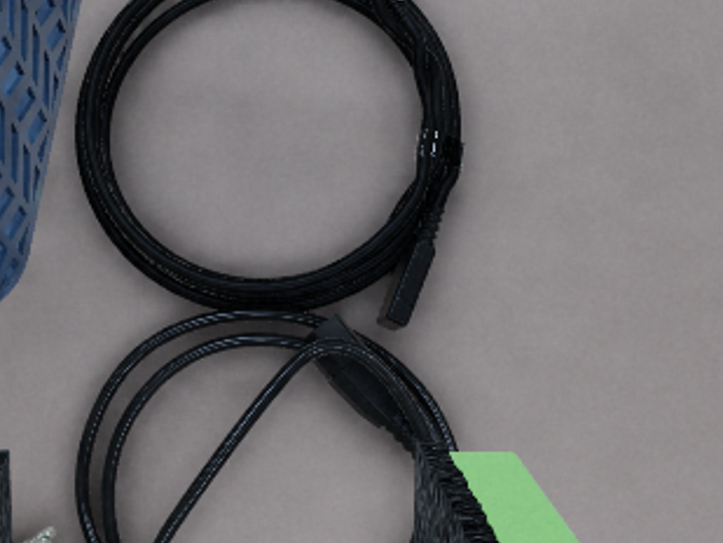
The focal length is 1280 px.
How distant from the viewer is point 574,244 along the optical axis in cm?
57.0

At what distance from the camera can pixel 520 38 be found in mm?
591

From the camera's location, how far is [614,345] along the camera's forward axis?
1.838 ft

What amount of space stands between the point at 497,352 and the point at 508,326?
0.012 metres

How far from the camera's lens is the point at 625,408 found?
554 millimetres

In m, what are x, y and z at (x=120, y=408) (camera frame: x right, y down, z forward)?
(-0.105, 0.060, 0.552)

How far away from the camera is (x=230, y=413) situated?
552 mm

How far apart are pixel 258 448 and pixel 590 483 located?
0.451 feet

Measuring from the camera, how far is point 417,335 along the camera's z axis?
560 mm

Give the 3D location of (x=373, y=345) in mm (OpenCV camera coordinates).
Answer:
(4, 31, 553)

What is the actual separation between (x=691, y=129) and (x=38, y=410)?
0.310m

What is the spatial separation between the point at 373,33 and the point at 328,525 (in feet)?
0.726

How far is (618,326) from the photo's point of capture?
562mm

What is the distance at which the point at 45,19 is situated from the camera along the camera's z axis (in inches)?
11.77

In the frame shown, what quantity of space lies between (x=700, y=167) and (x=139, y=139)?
9.72 inches

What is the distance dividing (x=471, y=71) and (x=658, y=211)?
10.2 centimetres

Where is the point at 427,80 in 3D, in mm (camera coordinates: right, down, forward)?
(28, -83, 567)

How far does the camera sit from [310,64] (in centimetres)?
58.8
